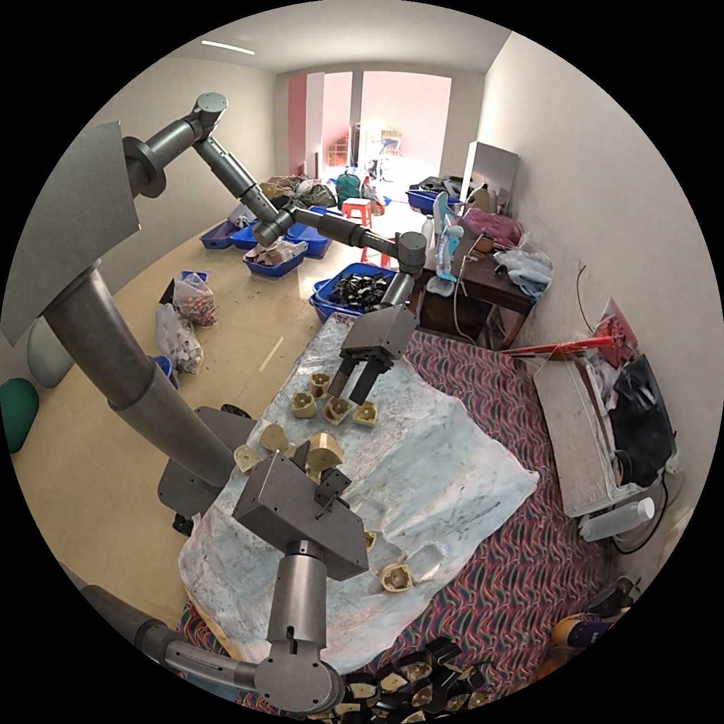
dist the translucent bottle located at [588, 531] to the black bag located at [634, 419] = 27.6 centimetres
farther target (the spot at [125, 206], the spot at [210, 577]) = the spot at [210, 577]
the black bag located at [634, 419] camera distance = 30.0 centimetres
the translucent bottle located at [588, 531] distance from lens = 30.9 centimetres
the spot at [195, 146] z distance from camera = 34.3 centimetres
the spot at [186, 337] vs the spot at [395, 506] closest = the spot at [395, 506]
